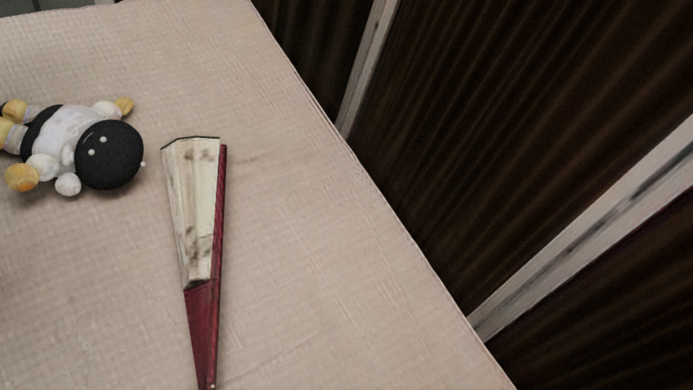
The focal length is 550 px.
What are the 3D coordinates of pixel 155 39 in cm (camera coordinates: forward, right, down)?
(78.5, -27.1, -22.1)

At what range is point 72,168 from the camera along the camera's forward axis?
0.619 metres

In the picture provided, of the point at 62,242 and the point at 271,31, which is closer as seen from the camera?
the point at 62,242

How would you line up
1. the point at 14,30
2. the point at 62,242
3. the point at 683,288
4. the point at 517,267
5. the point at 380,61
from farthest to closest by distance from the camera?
the point at 380,61 > the point at 517,267 > the point at 14,30 > the point at 683,288 > the point at 62,242

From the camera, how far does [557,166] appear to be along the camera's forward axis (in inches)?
31.07

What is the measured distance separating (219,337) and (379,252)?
21.4 cm

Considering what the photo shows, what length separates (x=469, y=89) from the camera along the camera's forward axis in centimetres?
90.1

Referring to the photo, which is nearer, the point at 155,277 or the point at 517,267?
the point at 155,277

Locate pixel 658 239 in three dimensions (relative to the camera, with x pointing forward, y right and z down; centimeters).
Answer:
(68.6, 38.9, 5.5)

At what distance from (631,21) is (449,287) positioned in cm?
63.5

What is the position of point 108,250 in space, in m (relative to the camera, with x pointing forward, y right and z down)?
(0.599, -0.258, 0.061)

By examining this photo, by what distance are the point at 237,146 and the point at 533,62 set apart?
0.425m

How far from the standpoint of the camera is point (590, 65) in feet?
2.292

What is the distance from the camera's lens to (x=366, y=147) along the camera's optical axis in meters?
1.249

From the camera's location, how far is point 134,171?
24.54 inches

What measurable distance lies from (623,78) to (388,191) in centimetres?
62.1

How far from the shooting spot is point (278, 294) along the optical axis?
61.6 centimetres

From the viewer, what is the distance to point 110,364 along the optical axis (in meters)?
0.537

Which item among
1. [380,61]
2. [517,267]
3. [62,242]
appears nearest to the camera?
[62,242]

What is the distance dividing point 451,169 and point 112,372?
0.668 meters

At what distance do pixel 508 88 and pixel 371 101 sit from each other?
15.63 inches

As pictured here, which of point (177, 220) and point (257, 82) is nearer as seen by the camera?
point (177, 220)

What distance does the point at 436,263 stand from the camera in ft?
3.738
